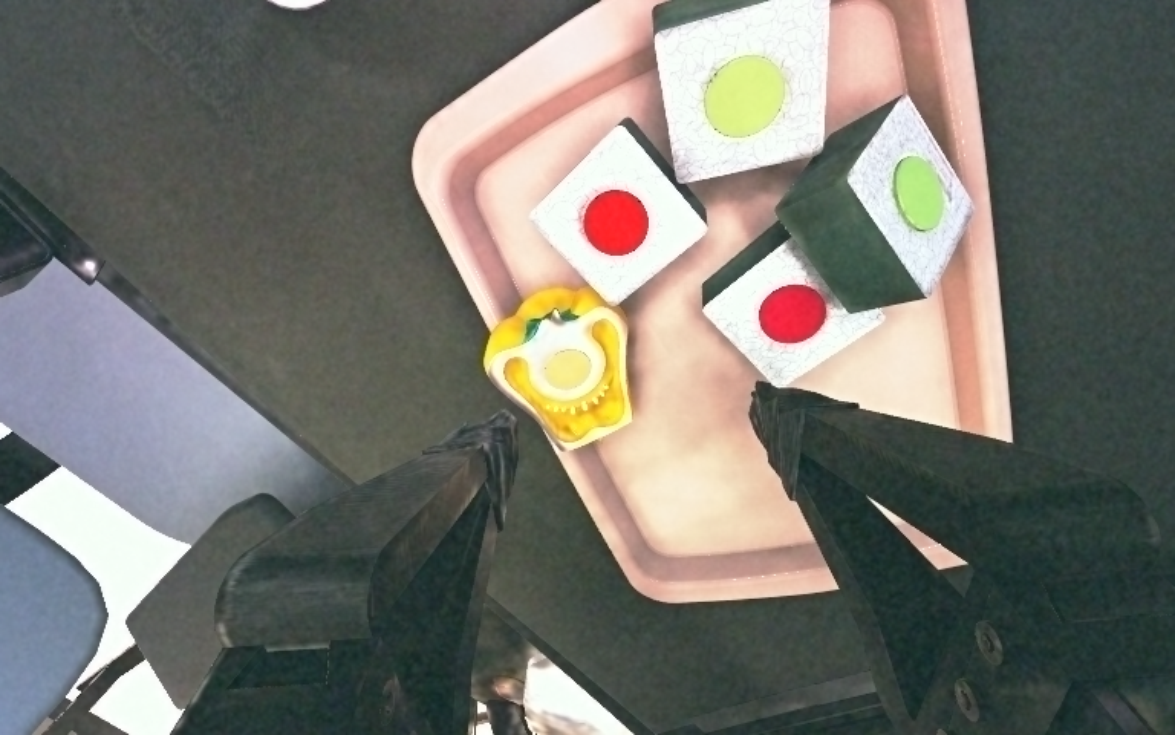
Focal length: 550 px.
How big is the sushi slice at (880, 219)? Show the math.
Actual span ~ 5.1 cm
Edges: (829, 134), (928, 298)
Span in pixels = sqrt((928 - 829)**2 + (298 - 134)**2) = 192 px
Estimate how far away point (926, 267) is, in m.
0.13
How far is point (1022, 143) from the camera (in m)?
0.15
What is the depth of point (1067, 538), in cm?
6.5
